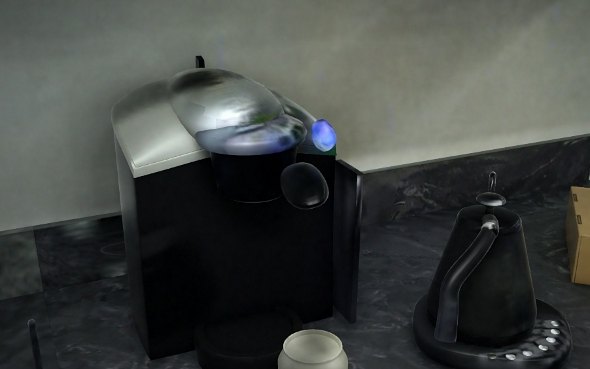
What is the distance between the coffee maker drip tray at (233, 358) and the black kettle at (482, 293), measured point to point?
29.7 cm
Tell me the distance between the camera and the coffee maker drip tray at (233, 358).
75.1 cm
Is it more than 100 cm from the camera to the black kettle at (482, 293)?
no
